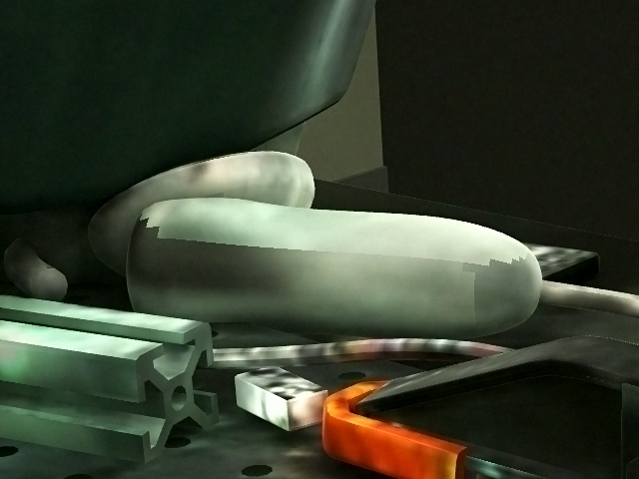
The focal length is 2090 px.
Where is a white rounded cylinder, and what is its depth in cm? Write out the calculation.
Position in the image: (286, 258)
Opposite edges: (91, 217), (541, 275)
Apparent size = sqrt((541 - 91)**2 + (275 - 217)**2) = 454 px
Physical size ~ 11.4 cm
Depth = focal length * physical size / apparent size = 2090 * 11.4 / 454 = 52.5 cm
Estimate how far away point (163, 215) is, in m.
0.507
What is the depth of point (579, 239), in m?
0.604
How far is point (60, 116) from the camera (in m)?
0.489
